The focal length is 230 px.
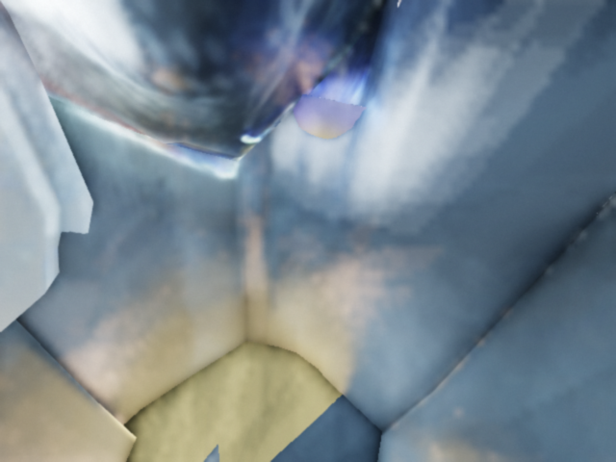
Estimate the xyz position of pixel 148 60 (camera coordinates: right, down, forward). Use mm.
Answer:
(-47, -51, 68)

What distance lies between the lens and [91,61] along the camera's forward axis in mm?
77

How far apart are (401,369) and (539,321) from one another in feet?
0.32

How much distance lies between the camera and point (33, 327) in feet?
0.34

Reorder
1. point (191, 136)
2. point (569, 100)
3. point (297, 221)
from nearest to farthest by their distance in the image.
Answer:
point (569, 100) < point (191, 136) < point (297, 221)

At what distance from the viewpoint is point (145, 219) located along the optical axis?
127 millimetres

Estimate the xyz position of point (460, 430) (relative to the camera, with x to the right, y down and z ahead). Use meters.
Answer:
(0.070, 0.091, 0.104)

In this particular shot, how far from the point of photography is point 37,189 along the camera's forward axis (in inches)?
3.32

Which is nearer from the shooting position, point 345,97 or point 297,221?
point 345,97

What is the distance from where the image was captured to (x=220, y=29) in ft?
0.24

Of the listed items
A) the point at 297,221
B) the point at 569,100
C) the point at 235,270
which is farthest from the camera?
the point at 235,270

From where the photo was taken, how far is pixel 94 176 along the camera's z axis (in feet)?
0.34

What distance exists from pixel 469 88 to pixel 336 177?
6.5cm

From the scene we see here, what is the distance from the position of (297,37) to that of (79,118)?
98 mm

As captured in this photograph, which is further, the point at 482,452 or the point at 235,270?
the point at 235,270

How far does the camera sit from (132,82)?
0.252ft

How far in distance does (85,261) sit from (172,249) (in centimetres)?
4.3

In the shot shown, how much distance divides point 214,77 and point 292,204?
0.268 feet

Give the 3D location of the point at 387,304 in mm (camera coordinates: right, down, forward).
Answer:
(48, 45, 138)

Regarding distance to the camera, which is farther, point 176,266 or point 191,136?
point 176,266

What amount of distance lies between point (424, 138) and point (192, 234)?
145 millimetres

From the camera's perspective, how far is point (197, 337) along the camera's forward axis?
194mm

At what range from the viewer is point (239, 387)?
196mm
